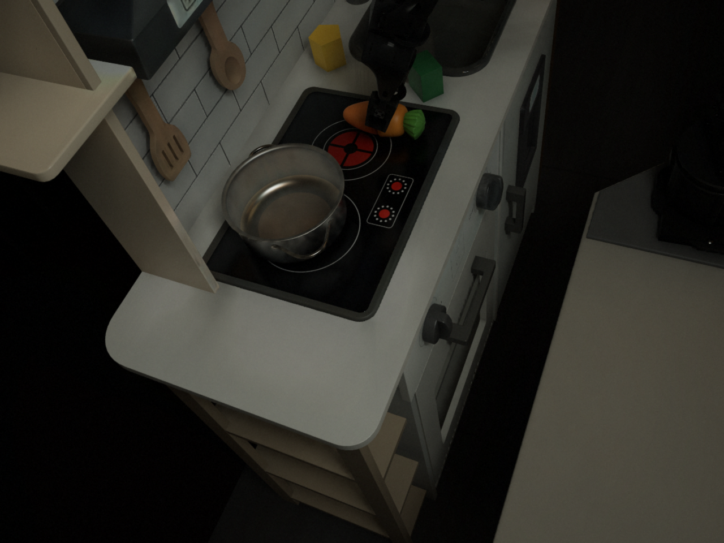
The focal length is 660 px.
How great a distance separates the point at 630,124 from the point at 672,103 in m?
0.110

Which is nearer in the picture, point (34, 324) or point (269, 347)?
point (269, 347)

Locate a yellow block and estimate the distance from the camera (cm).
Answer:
[322,46], 77.1 cm

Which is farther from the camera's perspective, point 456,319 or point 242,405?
point 456,319

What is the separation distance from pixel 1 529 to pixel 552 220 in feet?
3.766

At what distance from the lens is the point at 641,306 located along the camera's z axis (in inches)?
27.88

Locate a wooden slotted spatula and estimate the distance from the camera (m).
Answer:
[173,144], 0.607 m

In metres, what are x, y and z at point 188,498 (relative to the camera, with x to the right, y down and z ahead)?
(-0.293, 0.382, 1.109)

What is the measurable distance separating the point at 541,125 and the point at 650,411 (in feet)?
1.879

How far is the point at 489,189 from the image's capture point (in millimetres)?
730

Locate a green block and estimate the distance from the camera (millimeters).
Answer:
(425, 86), 732 millimeters

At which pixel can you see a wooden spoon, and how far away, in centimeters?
(232, 79), 67.1 centimeters

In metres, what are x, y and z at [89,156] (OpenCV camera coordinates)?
(-0.211, -0.089, 0.508)

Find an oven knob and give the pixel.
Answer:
(492,197)

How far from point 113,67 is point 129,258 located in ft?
3.391

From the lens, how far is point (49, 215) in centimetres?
144.5

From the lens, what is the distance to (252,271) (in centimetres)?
65.5

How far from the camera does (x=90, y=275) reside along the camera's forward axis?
1.401 meters

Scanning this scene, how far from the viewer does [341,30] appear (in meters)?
0.841

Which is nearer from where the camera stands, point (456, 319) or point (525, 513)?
point (525, 513)

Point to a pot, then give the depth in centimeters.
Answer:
(304, 214), 68.2 centimeters

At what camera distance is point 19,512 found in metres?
1.141

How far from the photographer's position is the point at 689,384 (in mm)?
655
